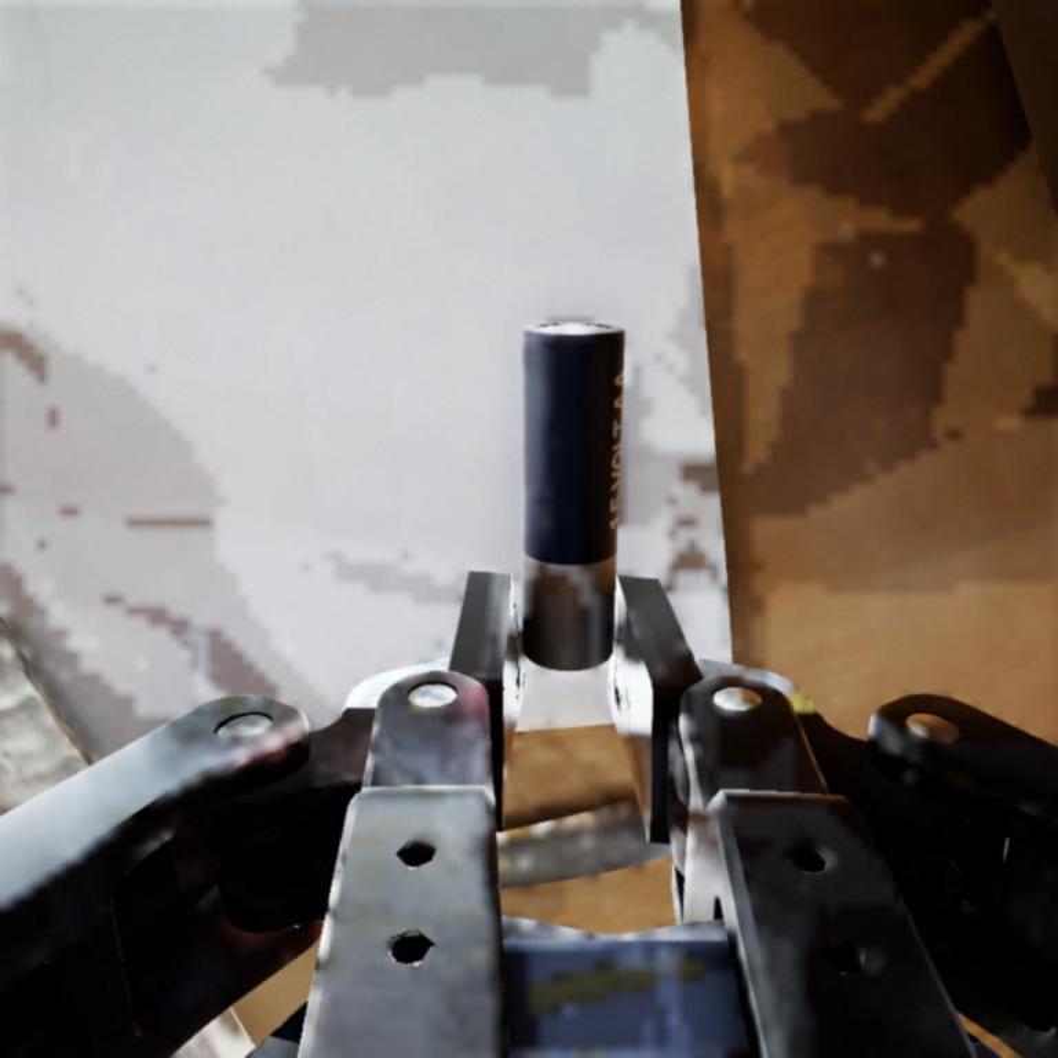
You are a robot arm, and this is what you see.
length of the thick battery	5 cm
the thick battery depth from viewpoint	13 cm
